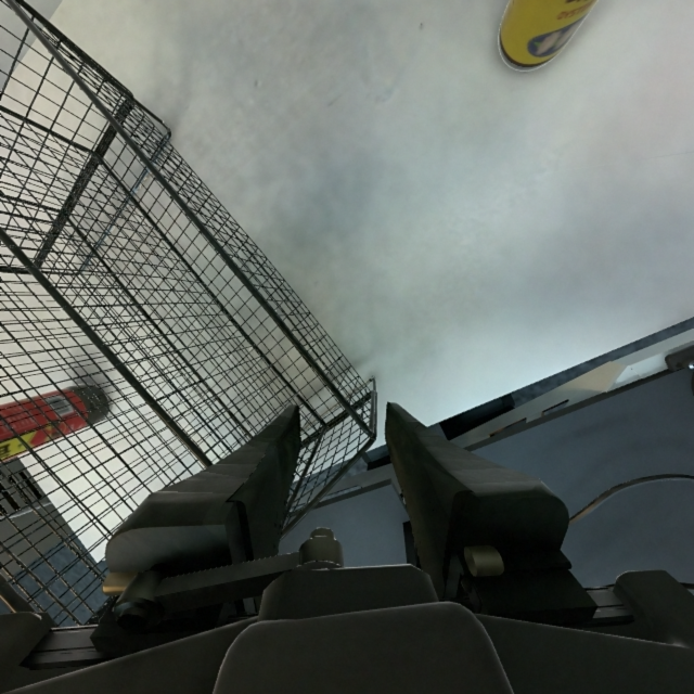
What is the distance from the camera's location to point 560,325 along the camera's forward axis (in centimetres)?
21.6

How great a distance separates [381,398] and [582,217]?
256 mm

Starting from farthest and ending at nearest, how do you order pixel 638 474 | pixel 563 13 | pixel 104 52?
pixel 104 52 > pixel 638 474 > pixel 563 13

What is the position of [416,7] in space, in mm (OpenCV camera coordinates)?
(60, -293, 189)

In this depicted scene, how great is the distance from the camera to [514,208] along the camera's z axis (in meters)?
0.204

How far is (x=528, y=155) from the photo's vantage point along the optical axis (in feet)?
0.642

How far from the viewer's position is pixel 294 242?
9.46 inches

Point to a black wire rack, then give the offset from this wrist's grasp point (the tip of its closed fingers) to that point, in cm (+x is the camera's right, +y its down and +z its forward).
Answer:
[15, 606], offset (-14.0, 7.3, -2.4)

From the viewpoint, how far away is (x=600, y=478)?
21.5 centimetres

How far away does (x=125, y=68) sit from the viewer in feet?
0.768

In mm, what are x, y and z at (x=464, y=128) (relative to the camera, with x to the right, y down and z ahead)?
(107, -199, 199)

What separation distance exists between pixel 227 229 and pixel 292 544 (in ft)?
1.325

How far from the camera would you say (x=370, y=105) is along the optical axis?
0.678 feet

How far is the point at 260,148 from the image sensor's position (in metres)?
0.228

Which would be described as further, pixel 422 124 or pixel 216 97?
pixel 216 97

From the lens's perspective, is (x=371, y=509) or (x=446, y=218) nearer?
(x=446, y=218)

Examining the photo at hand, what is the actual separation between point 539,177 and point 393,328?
0.186 meters

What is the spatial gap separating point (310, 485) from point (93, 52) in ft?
4.742
